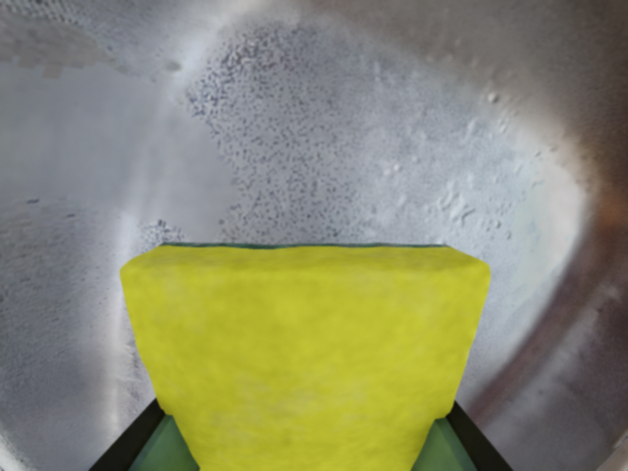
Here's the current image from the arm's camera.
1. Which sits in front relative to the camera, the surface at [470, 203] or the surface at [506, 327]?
the surface at [470, 203]
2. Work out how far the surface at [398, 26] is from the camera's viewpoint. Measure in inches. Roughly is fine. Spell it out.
four inches
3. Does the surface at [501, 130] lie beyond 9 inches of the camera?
no
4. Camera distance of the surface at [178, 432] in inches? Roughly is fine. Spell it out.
two inches
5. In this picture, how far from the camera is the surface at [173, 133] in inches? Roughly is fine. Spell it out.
five inches
